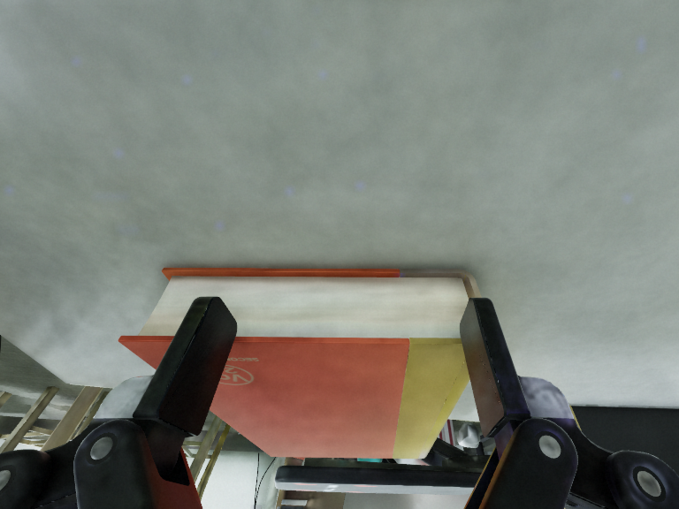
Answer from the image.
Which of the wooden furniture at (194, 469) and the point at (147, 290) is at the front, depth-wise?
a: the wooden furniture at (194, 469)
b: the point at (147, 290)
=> b
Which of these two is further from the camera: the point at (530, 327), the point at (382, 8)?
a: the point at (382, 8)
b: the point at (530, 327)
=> b
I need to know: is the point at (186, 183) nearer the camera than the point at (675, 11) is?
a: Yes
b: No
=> b
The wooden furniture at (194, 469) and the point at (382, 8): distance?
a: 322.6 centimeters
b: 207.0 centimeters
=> b
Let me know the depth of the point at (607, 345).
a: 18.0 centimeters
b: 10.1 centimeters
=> a
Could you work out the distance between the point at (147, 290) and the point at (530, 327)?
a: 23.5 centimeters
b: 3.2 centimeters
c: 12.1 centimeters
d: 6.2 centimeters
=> a
